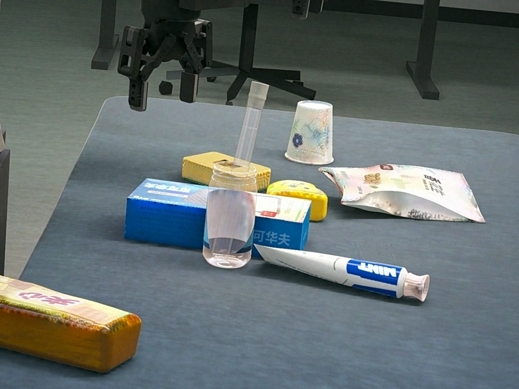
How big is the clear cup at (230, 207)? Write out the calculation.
Actual size ≈ 11.5 cm
Opposite edges: (225, 268), (234, 172)
Size in the image = √((234 − 225)² + (268 − 172)²) = 96 px
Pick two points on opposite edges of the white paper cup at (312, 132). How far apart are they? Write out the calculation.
Actual size ≈ 6.2 cm
Opposite edges: (291, 132), (332, 132)
Size in the image = 332 − 291 = 41 px
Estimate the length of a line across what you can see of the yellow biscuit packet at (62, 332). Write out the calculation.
Actual size ≈ 6.8 cm
Opposite edges: (55, 361), (72, 296)
Size in the image = √((72 − 55)² + (361 − 296)²) = 67 px
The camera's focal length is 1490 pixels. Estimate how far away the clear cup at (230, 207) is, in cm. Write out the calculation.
Depth = focal length × actual size / size in the image = 1490 × 11.5 / 96 = 178.5 cm
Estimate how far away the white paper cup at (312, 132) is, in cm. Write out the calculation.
Depth = focal length × actual size / size in the image = 1490 × 6.2 / 41 = 225.3 cm
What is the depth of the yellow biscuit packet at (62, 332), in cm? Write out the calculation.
Depth = focal length × actual size / size in the image = 1490 × 6.8 / 67 = 151.2 cm
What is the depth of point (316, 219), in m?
1.949
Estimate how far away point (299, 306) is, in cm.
164.4
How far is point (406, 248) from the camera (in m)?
1.879
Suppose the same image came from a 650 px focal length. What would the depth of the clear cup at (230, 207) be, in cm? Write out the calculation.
Depth = focal length × actual size / size in the image = 650 × 11.5 / 96 = 77.9 cm
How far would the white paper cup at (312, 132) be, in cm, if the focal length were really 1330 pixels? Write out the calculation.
Depth = focal length × actual size / size in the image = 1330 × 6.2 / 41 = 201.1 cm
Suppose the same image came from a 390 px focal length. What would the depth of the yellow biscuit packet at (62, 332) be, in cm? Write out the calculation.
Depth = focal length × actual size / size in the image = 390 × 6.8 / 67 = 39.6 cm
